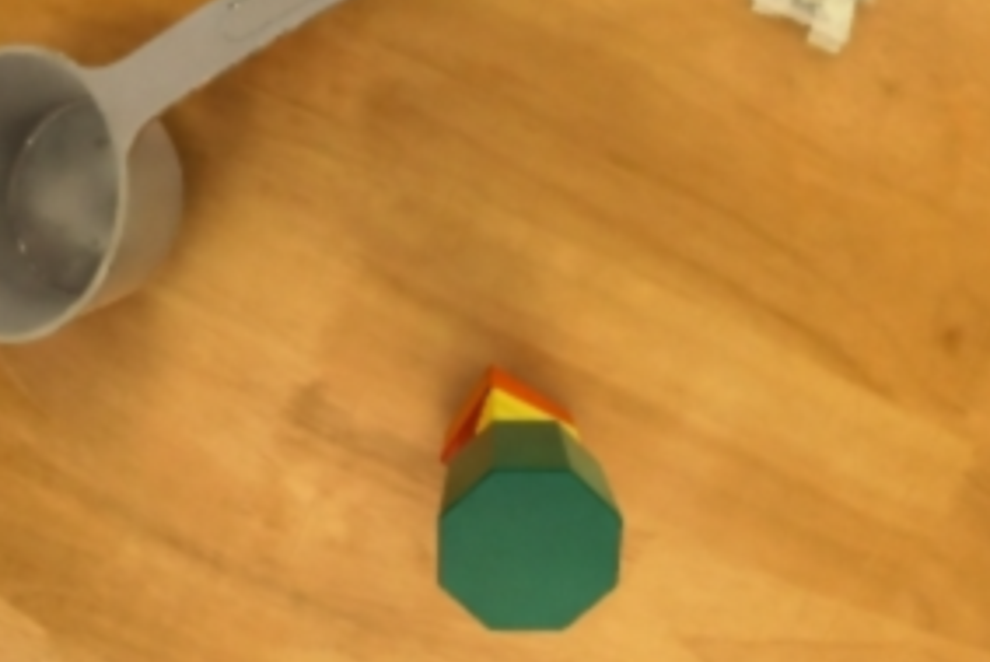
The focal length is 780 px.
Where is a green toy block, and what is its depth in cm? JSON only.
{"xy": [505, 499], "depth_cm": 15.0}
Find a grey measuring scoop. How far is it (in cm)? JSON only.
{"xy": [5, 166], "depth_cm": 23.9}
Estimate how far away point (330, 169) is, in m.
0.249
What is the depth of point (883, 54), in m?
0.246
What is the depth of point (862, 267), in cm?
25.3
